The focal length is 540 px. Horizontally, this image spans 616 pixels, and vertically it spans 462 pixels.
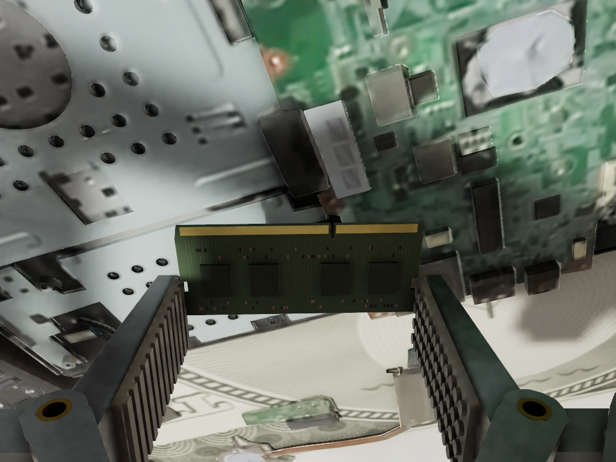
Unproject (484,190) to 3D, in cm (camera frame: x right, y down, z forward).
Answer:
(5.5, -1.3, 16.8)

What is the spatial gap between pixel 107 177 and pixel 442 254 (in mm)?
116

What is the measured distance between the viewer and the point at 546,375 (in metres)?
0.305

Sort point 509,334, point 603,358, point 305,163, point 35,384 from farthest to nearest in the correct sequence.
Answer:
1. point 603,358
2. point 509,334
3. point 35,384
4. point 305,163

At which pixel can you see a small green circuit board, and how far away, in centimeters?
(313, 415), 32.0 centimeters

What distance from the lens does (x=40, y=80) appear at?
0.467 ft

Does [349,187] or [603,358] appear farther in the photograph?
[603,358]

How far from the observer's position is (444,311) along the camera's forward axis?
13.6 cm

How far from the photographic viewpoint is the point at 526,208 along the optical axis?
0.585 feet

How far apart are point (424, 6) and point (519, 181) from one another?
6.8cm

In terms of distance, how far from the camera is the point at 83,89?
0.143m

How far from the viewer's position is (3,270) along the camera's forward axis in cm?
19.6

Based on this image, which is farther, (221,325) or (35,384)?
(35,384)

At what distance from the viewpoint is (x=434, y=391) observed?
131 millimetres

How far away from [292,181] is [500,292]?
0.097 metres

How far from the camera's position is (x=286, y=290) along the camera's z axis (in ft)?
0.506

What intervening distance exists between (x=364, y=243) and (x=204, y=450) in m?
0.263

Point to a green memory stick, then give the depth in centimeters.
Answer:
(300, 261), 14.9 centimeters

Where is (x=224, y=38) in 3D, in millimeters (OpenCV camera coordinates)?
(-21, -48, 135)
